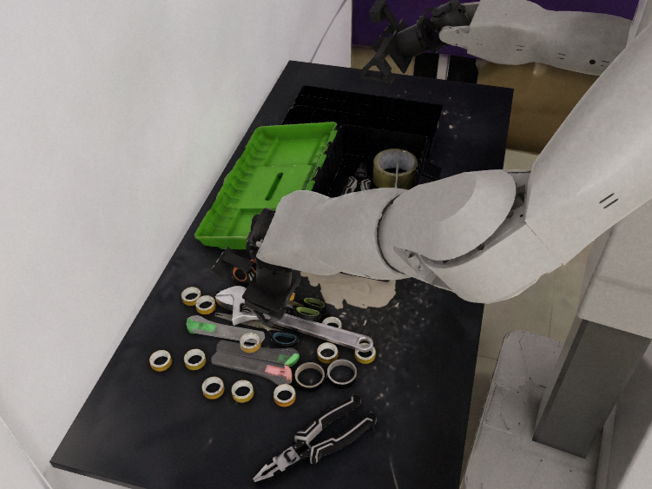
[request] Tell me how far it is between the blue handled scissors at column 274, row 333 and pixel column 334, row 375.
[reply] 0.133 m
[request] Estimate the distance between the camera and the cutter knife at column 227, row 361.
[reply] 1.117 m
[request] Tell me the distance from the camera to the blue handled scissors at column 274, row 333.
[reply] 1.156 m
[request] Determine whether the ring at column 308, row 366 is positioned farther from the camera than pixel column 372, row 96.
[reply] no
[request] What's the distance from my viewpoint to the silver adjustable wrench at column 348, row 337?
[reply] 1.132 m
